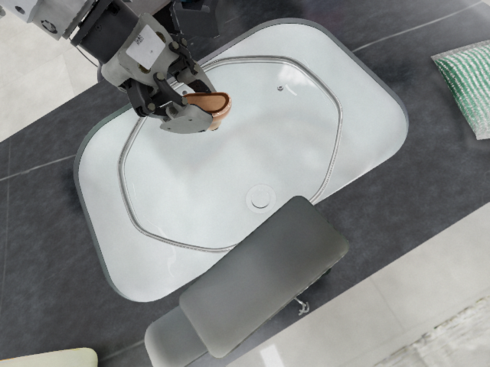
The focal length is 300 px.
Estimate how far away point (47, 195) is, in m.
0.456
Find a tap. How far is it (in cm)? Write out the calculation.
Position in the image: (284, 250)
Endpoints: (195, 331), (326, 219)
Size in the image = sqrt((326 - 195)^2 + (331 - 219)^2) = 172 px
True size: about 9.8 cm
Distance from the camera = focal length * true size / size in the image = 300 * 9.8 / 172 = 17.1 cm
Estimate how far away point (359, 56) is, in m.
0.426
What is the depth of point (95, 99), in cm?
51.0
